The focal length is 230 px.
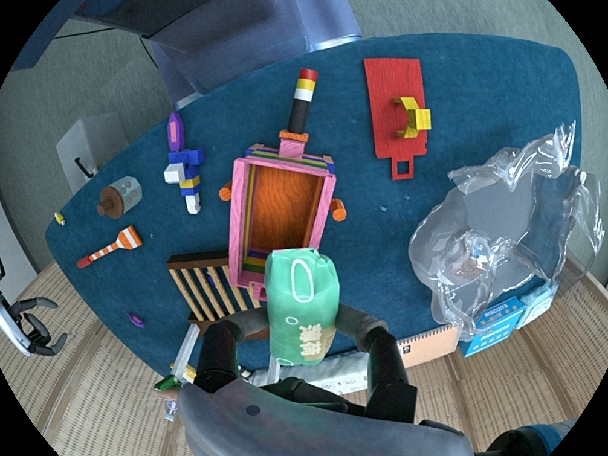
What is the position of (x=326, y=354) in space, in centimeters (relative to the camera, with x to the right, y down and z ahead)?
(5.3, 29.6, 48.0)

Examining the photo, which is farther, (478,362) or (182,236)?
(478,362)

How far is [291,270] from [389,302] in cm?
33.3

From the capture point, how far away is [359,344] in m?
0.114

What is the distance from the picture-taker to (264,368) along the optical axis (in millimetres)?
525

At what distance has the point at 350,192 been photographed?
0.293m

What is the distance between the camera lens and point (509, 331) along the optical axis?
0.408 meters

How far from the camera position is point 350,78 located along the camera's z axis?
22.5 centimetres

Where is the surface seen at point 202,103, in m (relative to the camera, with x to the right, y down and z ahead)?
(-0.126, -0.155, 0.239)

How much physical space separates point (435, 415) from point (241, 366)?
104.5cm

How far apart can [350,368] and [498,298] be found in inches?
15.66

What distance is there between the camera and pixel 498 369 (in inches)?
25.70

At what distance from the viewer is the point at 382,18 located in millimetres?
663

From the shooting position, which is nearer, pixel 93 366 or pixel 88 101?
pixel 93 366

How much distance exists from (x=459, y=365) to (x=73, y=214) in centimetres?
166.9

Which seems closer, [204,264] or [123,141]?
[204,264]

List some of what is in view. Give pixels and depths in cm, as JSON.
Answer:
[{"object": "plastic bag", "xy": [518, 206], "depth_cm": 28.9}, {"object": "ear", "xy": [175, 119], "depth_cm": 23.5}, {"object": "multicoloured wooden toy", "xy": [289, 201], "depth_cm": 25.7}, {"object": "jar", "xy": [129, 190], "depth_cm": 26.6}, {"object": "red slab", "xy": [392, 127], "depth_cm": 24.6}, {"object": "green snack pack", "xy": [291, 316], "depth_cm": 12.3}]

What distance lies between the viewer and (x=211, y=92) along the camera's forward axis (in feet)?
0.767
